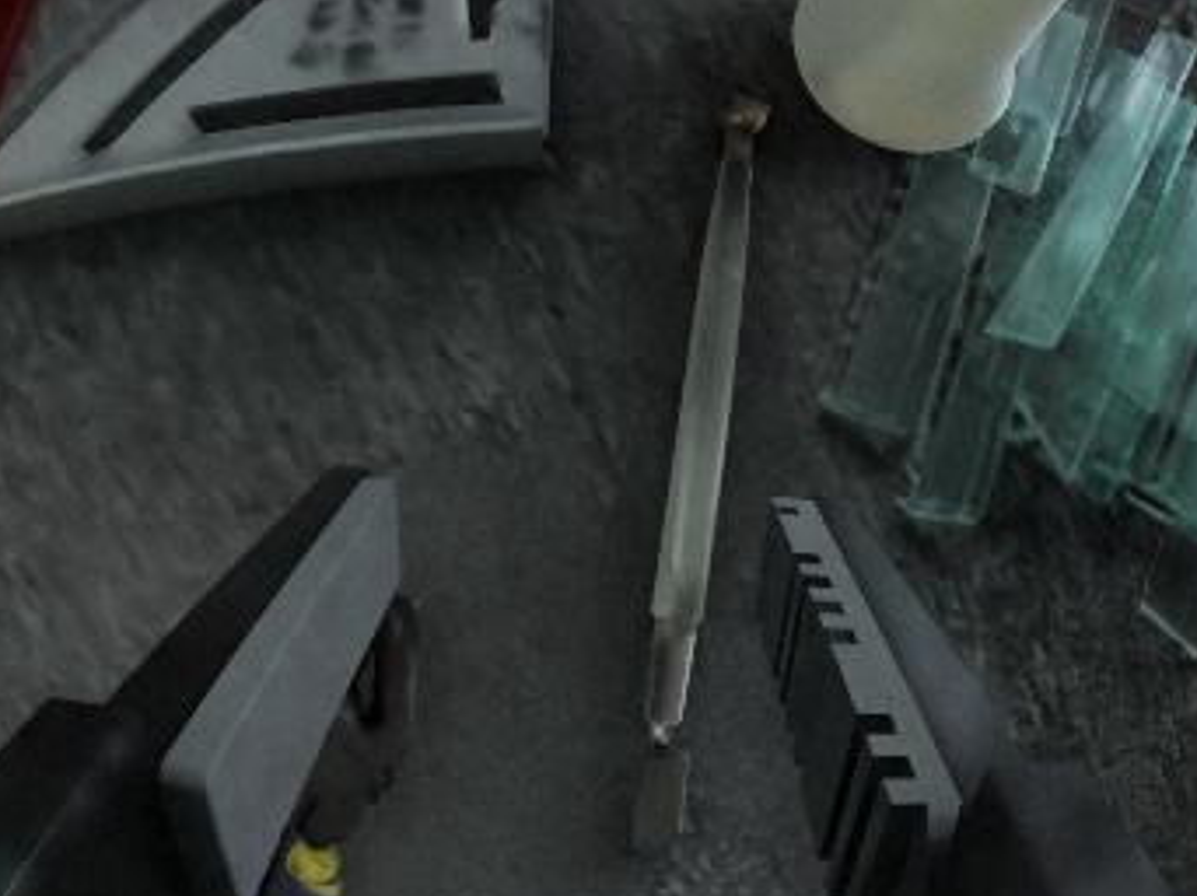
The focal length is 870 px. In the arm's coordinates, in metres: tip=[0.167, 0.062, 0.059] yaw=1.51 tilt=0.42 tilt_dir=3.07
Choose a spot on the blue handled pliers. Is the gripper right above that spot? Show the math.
Blue handled pliers: pixel (358, 785)
Spot straight below the gripper: (590, 538)
Gap right in the picture ~ -0.049 m
Gap up in the picture ~ -0.058 m
Picture right, in the arm's axes = (cos(yaw), sin(yaw)) = (cos(1.51), sin(1.51)) = (0.061, 0.998)
Picture up, in the arm's axes = (-sin(yaw), cos(yaw)) = (-0.998, 0.061)
Move = gap right * picture right + gap up * picture up = -0.049 * (0.061, 0.998) + (-0.058) * (-0.998, 0.061) = (0.055, -0.052) m
Goal = tip + move = (0.167, 0.062) + (0.055, -0.052) = (0.222, 0.010) m
Length of the move = sqrt(0.055**2 + (-0.052)**2) = 0.076 m
Lined up (within 0.02 m)? 0.076 >= 0.02, so no
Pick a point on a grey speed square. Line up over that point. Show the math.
Grey speed square: pixel (390, 29)
Spot straight below the gripper: (590, 538)
Gap right in the picture ~ -0.060 m
Gap up in the picture ~ 0.124 m
Picture right, in the arm's axes = (cos(yaw), sin(yaw)) = (cos(1.51), sin(1.51)) = (0.061, 0.998)
Picture up, in the arm's axes = (-sin(yaw), cos(yaw)) = (-0.998, 0.061)
Move = gap right * picture right + gap up * picture up = -0.060 * (0.061, 0.998) + 0.124 * (-0.998, 0.061) = (-0.127, -0.052) m
Goal = tip + move = (0.167, 0.062) + (-0.127, -0.052) = (0.040, 0.010) m
Length of the move = sqrt((-0.127)**2 + (-0.052)**2) = 0.137 m
Already lined up (within 0.02 m)? 0.137 >= 0.02, so no
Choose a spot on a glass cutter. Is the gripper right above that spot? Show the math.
Glass cutter: pixel (691, 519)
Spot straight below the gripper: (590, 538)
Gap right in the picture ~ 0.022 m
Gap up in the picture ~ 0.005 m
Picture right, in the arm's axes = (cos(yaw), sin(yaw)) = (cos(1.51), sin(1.51)) = (0.061, 0.998)
Picture up, in the arm's axes = (-sin(yaw), cos(yaw)) = (-0.998, 0.061)
Move = gap right * picture right + gap up * picture up = 0.022 * (0.061, 0.998) + 0.005 * (-0.998, 0.061) = (-0.004, 0.022) m
Goal = tip + move = (0.167, 0.062) + (-0.004, 0.022) = (0.163, 0.084) m
Length of the move = sqrt((-0.004)**2 + 0.022**2) = 0.022 m
Lined up (within 0.02 m)? 0.022 >= 0.02, so no
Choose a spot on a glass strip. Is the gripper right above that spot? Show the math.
Glass strip: pixel (1100, 194)
Spot straight below the gripper: (590, 538)
Gap right in the picture ~ 0.120 m
Gap up in the picture ~ 0.094 m
Picture right, in the arm's axes = (cos(yaw), sin(yaw)) = (cos(1.51), sin(1.51)) = (0.061, 0.998)
Picture up, in the arm's axes = (-sin(yaw), cos(yaw)) = (-0.998, 0.061)
Move = gap right * picture right + gap up * picture up = 0.120 * (0.061, 0.998) + 0.094 * (-0.998, 0.061) = (-0.086, 0.125) m
Goal = tip + move = (0.167, 0.062) + (-0.086, 0.125) = (0.081, 0.187) m
Length of the move = sqrt((-0.086)**2 + 0.125**2) = 0.152 m
Lined up (within 0.02 m)? 0.152 >= 0.02, so no
